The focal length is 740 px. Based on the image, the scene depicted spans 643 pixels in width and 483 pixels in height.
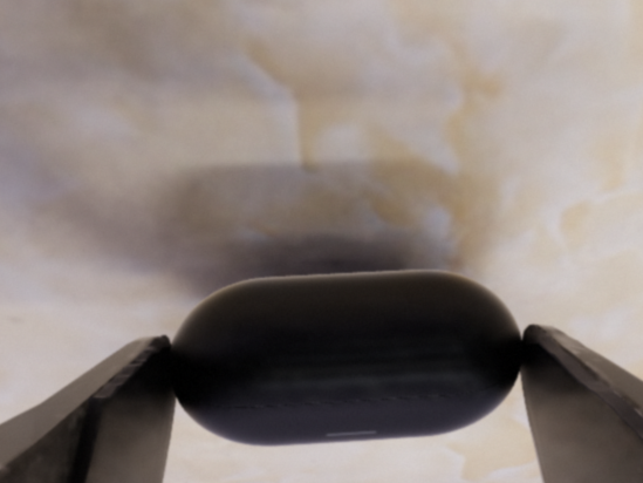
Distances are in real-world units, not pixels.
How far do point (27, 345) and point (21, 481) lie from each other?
95 mm

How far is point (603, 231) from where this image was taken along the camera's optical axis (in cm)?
15.2

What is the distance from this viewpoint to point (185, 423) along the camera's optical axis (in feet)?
0.684

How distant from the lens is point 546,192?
143mm

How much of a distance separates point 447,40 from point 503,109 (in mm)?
18

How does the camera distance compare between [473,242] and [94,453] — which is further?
[473,242]

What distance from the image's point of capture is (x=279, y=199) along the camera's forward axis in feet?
0.469

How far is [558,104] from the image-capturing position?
0.417ft

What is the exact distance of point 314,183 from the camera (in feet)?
0.459

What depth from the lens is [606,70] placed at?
12.2 cm

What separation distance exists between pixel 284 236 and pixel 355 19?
0.051 meters

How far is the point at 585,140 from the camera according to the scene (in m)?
0.133

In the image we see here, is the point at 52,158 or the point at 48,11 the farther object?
the point at 52,158

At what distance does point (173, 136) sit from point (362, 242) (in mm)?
44

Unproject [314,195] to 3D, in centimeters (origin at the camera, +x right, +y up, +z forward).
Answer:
(-0.1, 0.9, 14.2)

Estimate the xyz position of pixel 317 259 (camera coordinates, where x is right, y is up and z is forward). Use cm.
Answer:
(-0.1, -0.4, 15.7)
